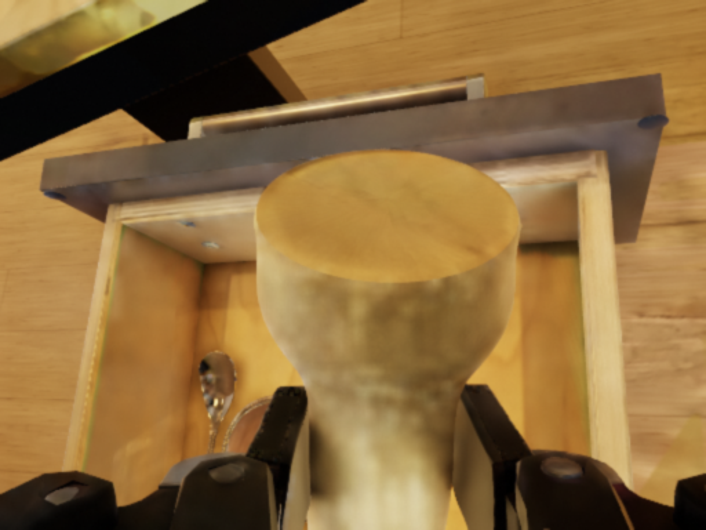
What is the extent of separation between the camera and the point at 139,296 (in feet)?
1.185

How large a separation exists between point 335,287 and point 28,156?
155.6cm

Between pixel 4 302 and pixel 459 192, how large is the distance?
144.1 cm

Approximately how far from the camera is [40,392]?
1217mm

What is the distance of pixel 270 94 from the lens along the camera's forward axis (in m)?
0.459

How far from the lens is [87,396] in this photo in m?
0.321

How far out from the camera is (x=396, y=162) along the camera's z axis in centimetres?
10.1

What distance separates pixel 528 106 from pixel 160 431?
0.902 ft

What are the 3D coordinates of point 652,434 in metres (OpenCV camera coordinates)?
(0.406, 0.229, 0.843)

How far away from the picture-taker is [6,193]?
4.633 feet

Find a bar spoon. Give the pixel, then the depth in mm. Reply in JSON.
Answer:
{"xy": [218, 398], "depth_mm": 391}

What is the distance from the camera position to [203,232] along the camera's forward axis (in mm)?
361

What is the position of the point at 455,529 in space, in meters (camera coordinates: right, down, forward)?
(0.054, 0.138, 0.324)

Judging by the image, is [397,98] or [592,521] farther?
[397,98]

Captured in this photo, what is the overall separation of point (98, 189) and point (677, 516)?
323 mm

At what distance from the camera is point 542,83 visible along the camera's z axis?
1044mm

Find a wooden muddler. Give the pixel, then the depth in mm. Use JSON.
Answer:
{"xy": [337, 279], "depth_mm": 77}

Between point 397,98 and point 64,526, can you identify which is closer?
point 64,526

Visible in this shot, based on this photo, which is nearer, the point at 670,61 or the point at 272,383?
the point at 272,383
